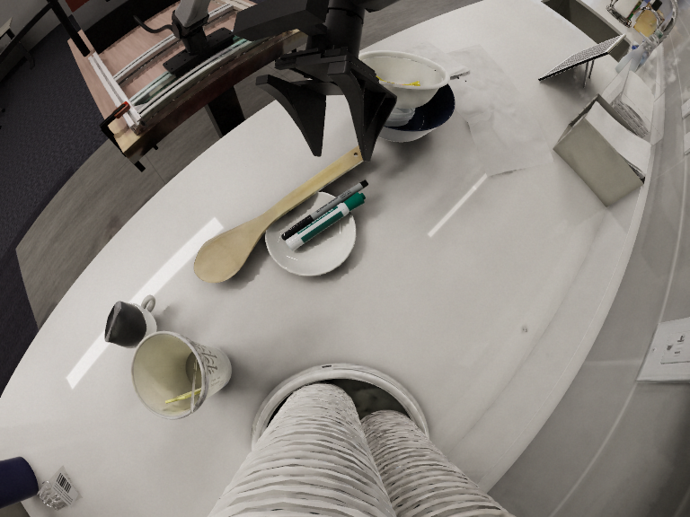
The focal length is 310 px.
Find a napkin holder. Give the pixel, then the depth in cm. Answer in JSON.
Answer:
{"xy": [580, 154], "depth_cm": 44.1}

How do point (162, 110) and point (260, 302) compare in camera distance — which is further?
point (162, 110)

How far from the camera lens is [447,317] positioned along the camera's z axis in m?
0.40

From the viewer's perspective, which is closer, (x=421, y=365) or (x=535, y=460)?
(x=535, y=460)

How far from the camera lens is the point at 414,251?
422 millimetres

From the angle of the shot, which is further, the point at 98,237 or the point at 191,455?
the point at 98,237

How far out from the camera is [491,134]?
48.7 centimetres

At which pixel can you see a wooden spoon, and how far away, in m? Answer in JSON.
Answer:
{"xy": [210, 260], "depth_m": 0.380}

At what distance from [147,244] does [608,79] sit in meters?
1.28

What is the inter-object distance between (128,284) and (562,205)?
2.431 ft

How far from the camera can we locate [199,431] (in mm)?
343

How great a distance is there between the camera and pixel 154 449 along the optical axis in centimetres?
32.9

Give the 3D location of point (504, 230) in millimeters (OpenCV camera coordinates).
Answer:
(249, -44, 436)

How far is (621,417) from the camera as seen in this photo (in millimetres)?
170

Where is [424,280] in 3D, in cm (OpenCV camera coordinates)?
(10.8, 3.0, 41.1)

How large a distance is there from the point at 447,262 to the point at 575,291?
22.4 cm

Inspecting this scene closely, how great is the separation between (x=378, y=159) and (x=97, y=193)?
1.75m

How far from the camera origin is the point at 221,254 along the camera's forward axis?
384 millimetres

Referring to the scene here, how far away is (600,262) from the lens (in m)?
0.37
